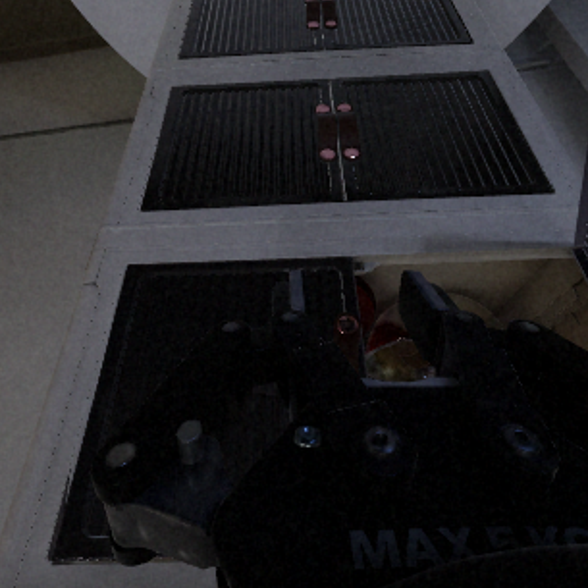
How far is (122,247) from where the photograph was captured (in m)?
0.330

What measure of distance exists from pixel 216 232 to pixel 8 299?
688mm

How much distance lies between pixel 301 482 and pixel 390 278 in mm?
377

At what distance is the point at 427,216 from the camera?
33.4cm

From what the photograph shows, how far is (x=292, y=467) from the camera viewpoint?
7.4 centimetres

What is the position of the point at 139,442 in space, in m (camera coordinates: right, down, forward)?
(-0.031, 0.029, 0.077)

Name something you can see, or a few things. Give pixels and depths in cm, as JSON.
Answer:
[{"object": "cabinet tier", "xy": [459, 141], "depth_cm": 38.9}]

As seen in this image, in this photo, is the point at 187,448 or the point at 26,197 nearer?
the point at 187,448

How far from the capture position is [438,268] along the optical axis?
0.412 meters

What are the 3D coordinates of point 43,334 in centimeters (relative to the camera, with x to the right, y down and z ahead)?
(-48.3, 6.7, 72.7)

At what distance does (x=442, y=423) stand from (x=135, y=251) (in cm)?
30.5

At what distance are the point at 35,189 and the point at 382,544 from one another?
1.140 metres

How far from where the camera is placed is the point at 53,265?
0.805 metres

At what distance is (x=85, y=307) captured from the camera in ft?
0.993

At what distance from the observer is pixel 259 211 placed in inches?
13.54

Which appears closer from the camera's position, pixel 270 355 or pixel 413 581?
pixel 413 581

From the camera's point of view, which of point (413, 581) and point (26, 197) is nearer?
point (413, 581)

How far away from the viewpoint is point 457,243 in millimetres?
320
